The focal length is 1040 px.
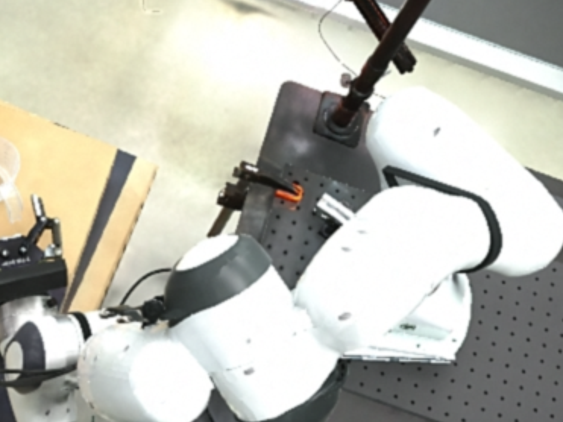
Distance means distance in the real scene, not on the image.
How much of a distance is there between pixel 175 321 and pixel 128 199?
2.482 ft

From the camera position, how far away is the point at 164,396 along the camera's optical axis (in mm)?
1005

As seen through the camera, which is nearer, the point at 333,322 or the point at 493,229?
the point at 333,322

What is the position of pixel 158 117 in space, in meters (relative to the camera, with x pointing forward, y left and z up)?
(2.501, 0.297, 0.225)

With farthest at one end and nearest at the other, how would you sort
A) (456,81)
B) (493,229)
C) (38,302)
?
(456,81) > (38,302) > (493,229)

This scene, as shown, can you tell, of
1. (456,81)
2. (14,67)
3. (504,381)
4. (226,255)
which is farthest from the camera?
(456,81)

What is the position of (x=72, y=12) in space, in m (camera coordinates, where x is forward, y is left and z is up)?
(2.559, 0.522, 0.494)

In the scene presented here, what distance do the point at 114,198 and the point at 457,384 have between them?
629 mm

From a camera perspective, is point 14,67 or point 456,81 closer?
point 14,67

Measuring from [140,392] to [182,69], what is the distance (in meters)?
1.66

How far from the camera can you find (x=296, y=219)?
5.085ft

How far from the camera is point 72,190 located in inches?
62.63

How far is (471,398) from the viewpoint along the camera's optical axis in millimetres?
1505

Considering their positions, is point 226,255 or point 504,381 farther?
point 504,381

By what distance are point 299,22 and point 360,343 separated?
1.84 metres

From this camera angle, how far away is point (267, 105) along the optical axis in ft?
8.52

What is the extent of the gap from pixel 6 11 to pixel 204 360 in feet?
5.71

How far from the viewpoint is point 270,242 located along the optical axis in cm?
152.3

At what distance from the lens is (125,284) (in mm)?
2303

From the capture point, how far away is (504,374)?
153.5 centimetres

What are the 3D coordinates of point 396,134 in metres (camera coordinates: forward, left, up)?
(1.160, -0.127, 0.085)

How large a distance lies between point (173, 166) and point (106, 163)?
83.3 centimetres

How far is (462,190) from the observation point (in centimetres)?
111.3
